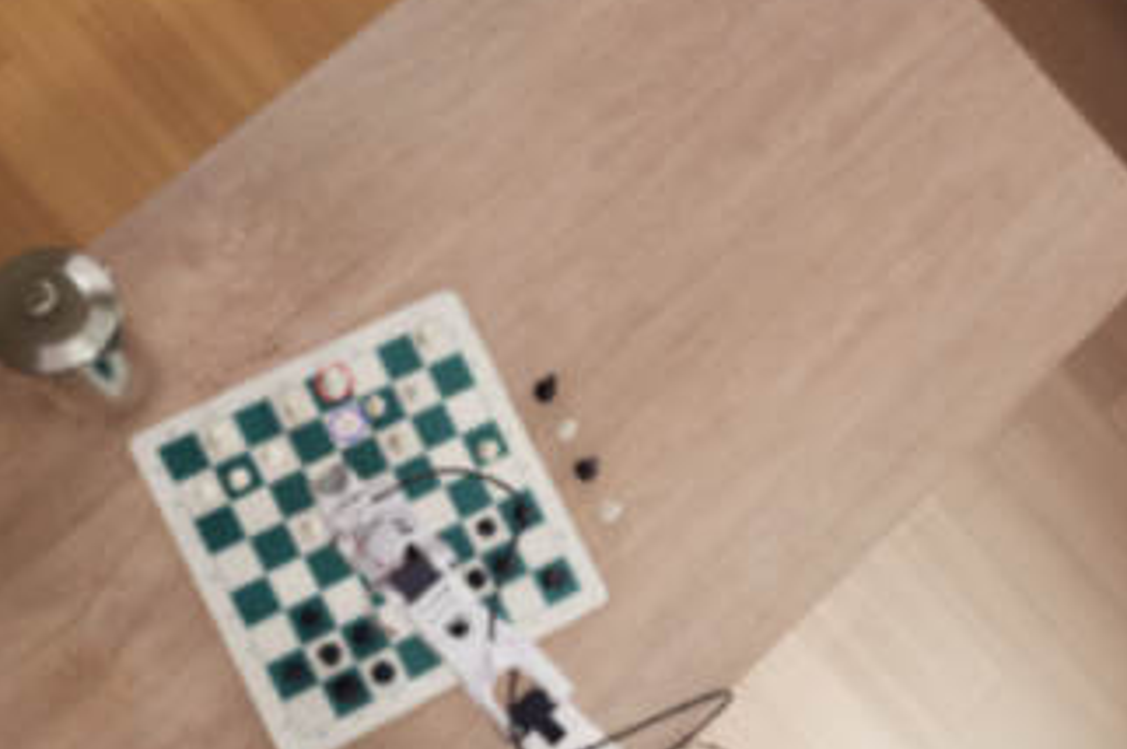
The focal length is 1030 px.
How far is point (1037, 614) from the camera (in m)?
1.914
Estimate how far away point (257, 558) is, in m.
0.982
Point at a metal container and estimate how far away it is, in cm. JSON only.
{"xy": [82, 393], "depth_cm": 85.9}
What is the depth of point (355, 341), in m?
1.022
